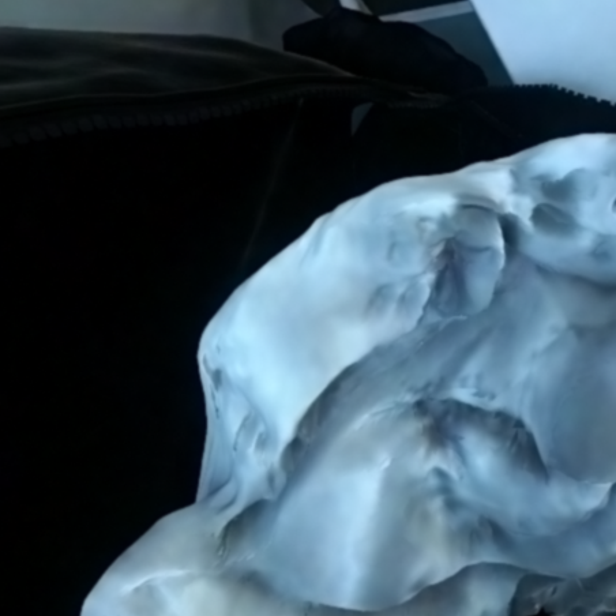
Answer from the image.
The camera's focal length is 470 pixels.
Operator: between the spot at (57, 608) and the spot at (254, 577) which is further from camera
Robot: The spot at (57, 608), it's more distant.
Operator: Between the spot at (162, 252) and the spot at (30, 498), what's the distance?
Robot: About 3.9 in, straight-line.
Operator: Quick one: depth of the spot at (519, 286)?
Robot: About 3.6 in from the camera.
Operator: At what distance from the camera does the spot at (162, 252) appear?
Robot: The camera is 8.2 in from the spot at (162, 252).
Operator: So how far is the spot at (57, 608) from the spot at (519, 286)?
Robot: I'd say 9.0 in.
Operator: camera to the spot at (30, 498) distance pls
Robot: I'd say 7.7 in.
